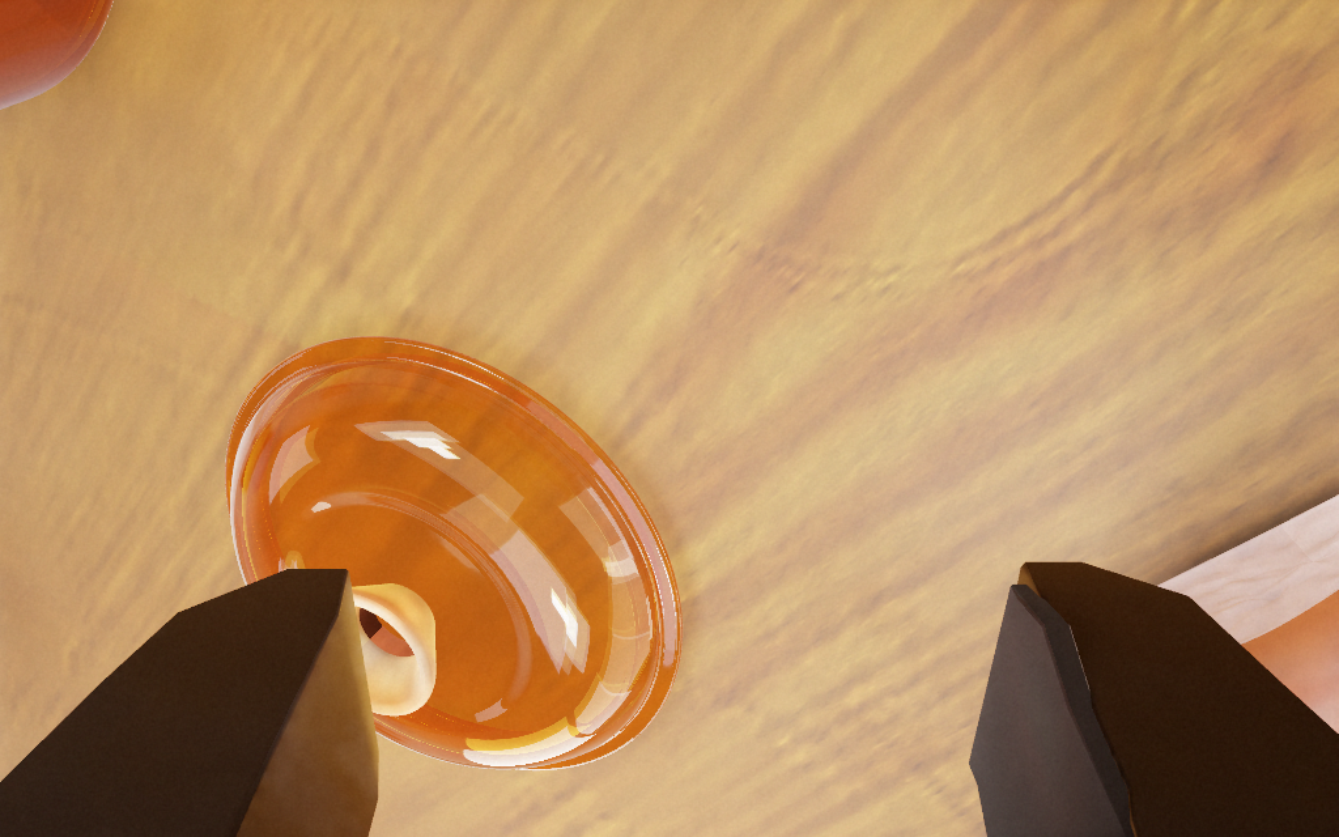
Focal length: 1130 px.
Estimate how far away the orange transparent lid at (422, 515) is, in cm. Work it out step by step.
Physical size: about 8.5 cm
Edges: (285, 358), (624, 745)
Size in pixels = sqrt((624 - 285)^2 + (745 - 358)^2) = 514 px
Distance = focal length * physical size / size in pixels = 1130 * 8.5 / 514 = 18.7 cm
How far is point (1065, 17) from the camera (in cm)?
12.3
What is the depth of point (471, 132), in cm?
15.6
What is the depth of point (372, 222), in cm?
17.0
